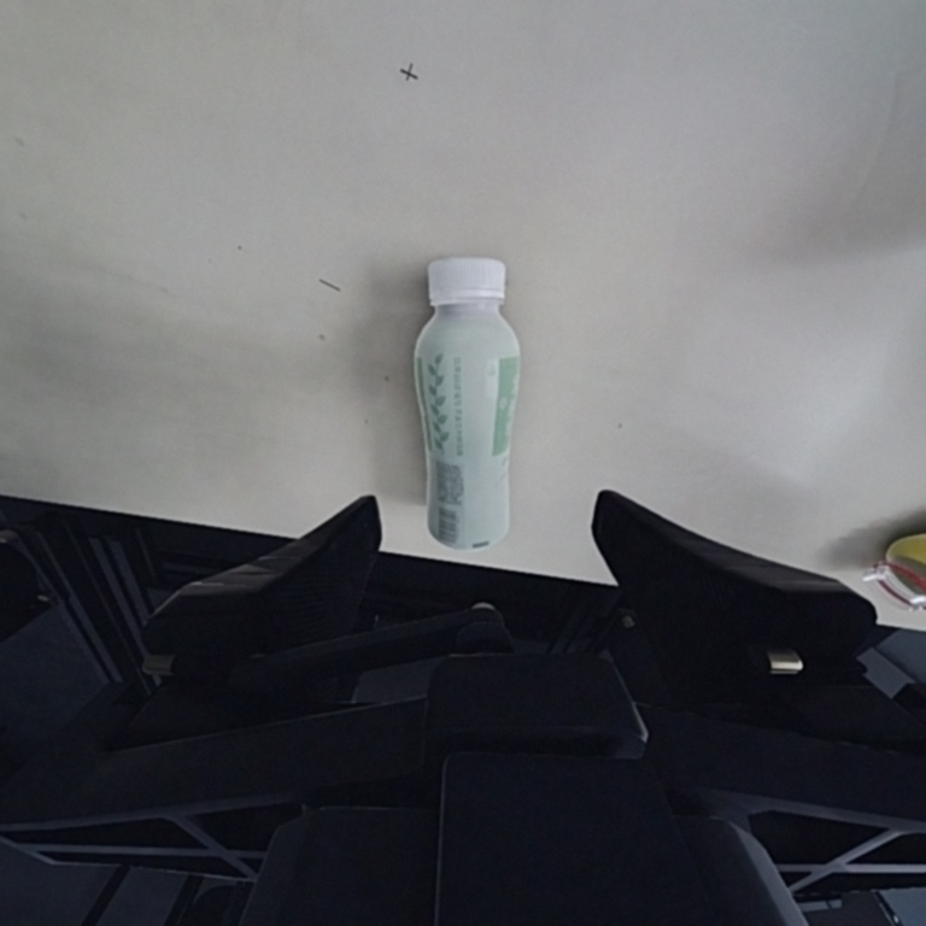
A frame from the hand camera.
side offset from the gripper to point (338, 151) = 3.1 in left
approach-axis distance from the fingertips to the pale green bottle at (455, 365) = 1.8 in
point (87, 88) forward offset from fingertips along the gripper's axis = 4.0 in
side offset from the gripper to point (784, 175) = 6.5 in right
gripper-frame in-plane fingertip move to the pale green bottle at (455, 365) = 0.6 in left, then 2.2 in up
point (338, 151) distance along gripper axis = 4.1 in
